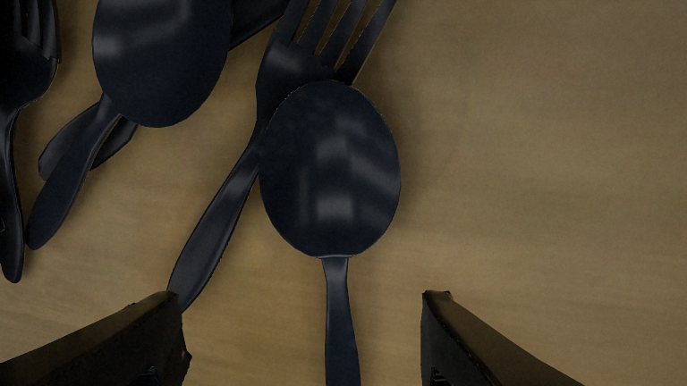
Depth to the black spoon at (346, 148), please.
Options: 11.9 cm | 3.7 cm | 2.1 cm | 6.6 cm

11.9 cm

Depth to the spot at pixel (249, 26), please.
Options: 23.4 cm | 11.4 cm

11.4 cm

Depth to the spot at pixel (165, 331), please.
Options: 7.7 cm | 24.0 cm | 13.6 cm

7.7 cm

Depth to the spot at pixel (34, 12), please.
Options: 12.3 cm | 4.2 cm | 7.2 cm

12.3 cm

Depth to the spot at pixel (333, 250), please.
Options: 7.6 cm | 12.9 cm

12.9 cm

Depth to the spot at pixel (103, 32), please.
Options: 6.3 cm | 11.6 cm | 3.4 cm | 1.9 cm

11.6 cm

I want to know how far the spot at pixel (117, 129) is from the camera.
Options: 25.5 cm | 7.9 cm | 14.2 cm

14.2 cm

